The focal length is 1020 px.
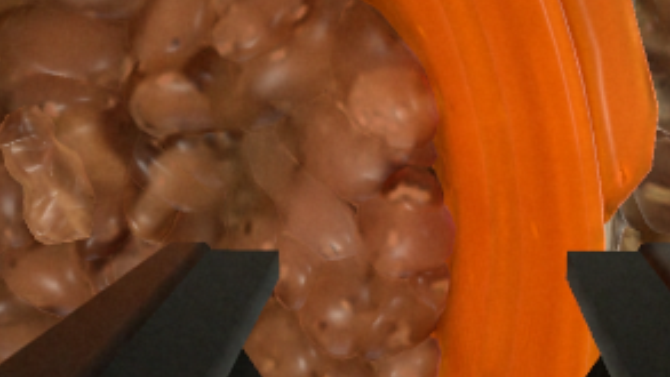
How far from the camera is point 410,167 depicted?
252mm

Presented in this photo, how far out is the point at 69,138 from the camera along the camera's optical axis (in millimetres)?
262

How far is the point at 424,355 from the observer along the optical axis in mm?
250

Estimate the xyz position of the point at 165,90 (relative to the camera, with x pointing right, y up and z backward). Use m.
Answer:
(-0.043, 0.025, -0.264)

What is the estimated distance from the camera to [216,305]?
0.294 feet

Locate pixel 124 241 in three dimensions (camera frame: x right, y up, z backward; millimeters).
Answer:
(-55, -14, -270)

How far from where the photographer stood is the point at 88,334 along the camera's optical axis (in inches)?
3.13

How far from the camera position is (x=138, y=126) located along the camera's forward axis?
27.2 cm

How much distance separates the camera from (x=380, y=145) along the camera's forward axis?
0.253 metres

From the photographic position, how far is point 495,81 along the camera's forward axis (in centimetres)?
20.9

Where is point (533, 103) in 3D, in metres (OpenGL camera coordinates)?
(0.034, 0.015, -0.176)

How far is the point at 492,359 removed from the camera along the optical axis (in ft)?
0.716
